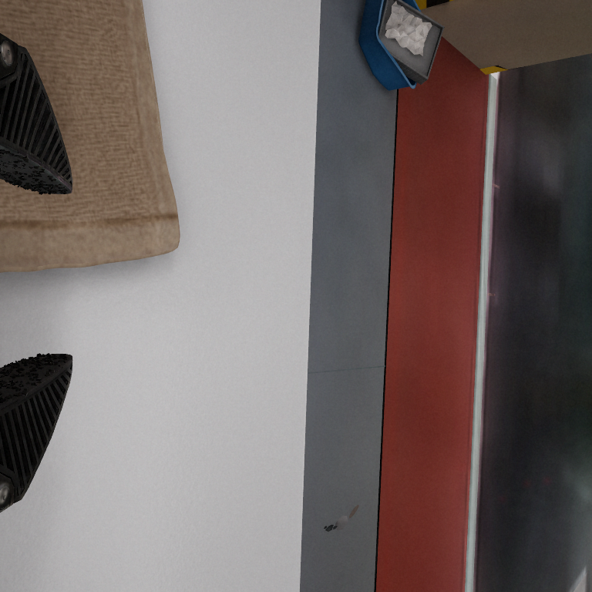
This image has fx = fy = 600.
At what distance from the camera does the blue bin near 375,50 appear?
184cm
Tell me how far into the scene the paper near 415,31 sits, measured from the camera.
189cm
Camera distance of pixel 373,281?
198cm
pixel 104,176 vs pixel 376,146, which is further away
Pixel 376,146
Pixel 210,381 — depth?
32cm
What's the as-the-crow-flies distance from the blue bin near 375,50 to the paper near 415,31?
16cm
